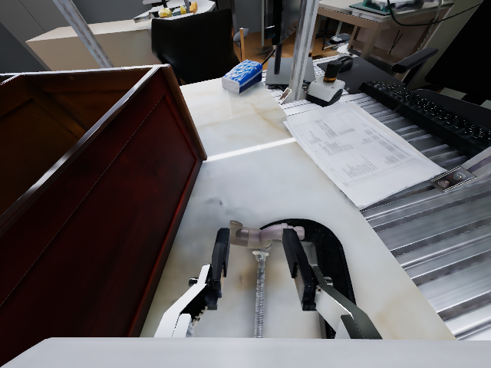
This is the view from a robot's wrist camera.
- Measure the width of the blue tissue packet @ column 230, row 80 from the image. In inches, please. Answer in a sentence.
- For the blue tissue packet @ column 230, row 80, the width is 3.9 inches.
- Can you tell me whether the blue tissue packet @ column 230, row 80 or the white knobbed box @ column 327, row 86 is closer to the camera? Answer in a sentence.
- Between the blue tissue packet @ column 230, row 80 and the white knobbed box @ column 327, row 86, the one that comes first in depth is the white knobbed box.
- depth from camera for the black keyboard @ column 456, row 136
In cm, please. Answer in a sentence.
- From where the picture was taken, the black keyboard @ column 456, row 136 is about 34.9 centimetres away.
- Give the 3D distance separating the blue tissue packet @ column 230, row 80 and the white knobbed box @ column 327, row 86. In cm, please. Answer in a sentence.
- The distance from the blue tissue packet @ column 230, row 80 to the white knobbed box @ column 327, row 86 is 31.0 centimetres.
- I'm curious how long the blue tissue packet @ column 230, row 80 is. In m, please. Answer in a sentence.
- The length of the blue tissue packet @ column 230, row 80 is about 0.160 metres.
